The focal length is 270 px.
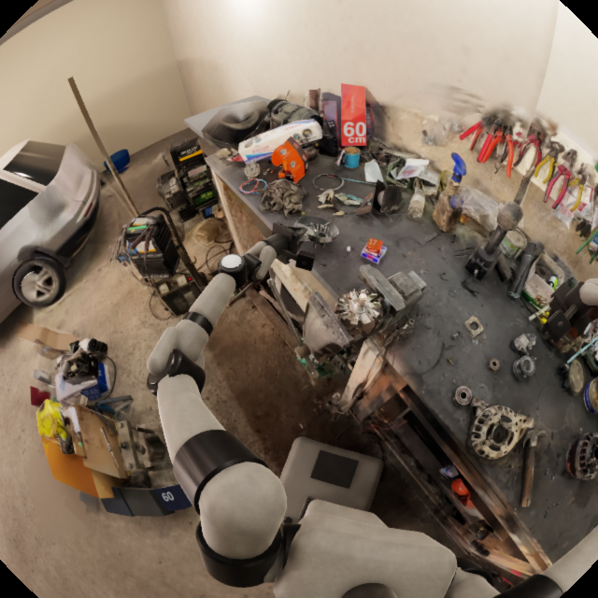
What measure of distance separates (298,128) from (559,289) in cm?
102.7

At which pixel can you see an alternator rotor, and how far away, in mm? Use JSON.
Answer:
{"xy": [348, 308], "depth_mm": 524}

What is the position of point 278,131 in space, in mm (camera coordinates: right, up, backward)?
(-83, 696, -985)

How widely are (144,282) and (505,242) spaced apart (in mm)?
2351

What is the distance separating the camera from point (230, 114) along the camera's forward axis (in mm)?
1140

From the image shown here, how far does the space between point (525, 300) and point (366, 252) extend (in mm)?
553

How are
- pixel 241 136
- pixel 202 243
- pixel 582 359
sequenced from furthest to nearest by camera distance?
pixel 202 243
pixel 241 136
pixel 582 359

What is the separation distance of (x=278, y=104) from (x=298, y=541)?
62.65 inches

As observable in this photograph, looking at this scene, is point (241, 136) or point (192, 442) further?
point (241, 136)

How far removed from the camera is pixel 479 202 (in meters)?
0.758

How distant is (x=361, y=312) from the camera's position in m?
0.513

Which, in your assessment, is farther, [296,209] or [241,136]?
[241,136]

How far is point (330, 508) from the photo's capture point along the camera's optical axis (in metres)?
0.441

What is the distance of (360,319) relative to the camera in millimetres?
512

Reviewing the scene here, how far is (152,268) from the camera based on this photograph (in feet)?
4.751

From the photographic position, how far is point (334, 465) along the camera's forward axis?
3.724 feet

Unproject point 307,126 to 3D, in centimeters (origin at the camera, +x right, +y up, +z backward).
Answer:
(3.6, 69.6, -95.2)

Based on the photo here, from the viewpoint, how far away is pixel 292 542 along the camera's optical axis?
211mm

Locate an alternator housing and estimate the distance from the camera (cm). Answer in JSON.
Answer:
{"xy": [477, 404], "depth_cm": 50.1}
